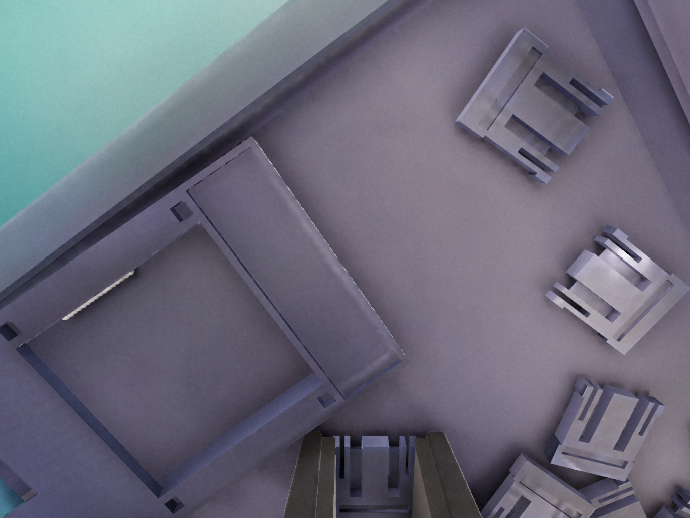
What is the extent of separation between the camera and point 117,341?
0.091 m

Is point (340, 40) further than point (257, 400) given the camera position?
No

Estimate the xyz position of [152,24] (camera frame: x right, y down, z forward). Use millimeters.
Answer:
(-40, -49, 85)

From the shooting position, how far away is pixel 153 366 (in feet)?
0.302

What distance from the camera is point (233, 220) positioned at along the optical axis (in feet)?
0.243

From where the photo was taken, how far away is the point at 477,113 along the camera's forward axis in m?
0.073

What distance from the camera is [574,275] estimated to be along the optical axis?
82 millimetres

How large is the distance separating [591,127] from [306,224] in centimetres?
5.8

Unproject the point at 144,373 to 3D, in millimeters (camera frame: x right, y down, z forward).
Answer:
(-45, 26, 93)

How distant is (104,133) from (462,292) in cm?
8.6

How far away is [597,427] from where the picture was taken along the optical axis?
9.1 centimetres

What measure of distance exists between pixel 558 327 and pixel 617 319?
11 mm

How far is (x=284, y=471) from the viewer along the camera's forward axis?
3.92 inches

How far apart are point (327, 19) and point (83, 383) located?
9.2cm

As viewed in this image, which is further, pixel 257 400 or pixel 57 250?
pixel 257 400

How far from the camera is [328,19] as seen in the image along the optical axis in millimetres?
63

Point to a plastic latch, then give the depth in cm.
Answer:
(374, 495), 9.2 cm

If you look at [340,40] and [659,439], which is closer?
[340,40]
